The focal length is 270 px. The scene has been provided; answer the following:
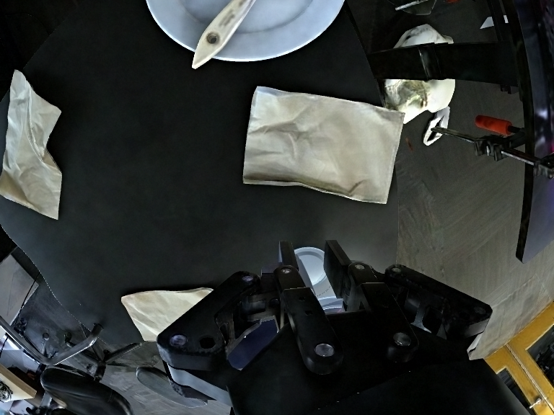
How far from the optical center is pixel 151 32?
0.20 metres

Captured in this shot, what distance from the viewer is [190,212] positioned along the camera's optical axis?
0.934ft

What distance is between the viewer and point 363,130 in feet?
0.87

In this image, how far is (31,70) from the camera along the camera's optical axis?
188 millimetres

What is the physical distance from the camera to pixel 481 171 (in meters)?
1.13

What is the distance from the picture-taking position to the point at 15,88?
0.595 feet

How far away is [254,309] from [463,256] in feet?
5.58

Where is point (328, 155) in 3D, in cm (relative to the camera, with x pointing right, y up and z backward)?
(5.2, 5.2, -27.2)

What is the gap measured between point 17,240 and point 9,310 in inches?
49.60

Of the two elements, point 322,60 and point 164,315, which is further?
point 164,315

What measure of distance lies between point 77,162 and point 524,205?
22.13 inches

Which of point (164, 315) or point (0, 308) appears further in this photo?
point (0, 308)

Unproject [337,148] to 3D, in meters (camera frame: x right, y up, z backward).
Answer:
(0.062, 0.060, -0.270)

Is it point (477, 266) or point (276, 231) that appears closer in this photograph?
point (276, 231)

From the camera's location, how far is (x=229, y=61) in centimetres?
22.5

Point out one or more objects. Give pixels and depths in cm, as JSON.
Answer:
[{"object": "tan napkin", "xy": [335, 132], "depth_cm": 26.3}, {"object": "crumpled napkin", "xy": [41, 186], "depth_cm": 24.3}]

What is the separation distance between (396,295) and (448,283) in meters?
1.73

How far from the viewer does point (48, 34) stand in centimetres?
64.9
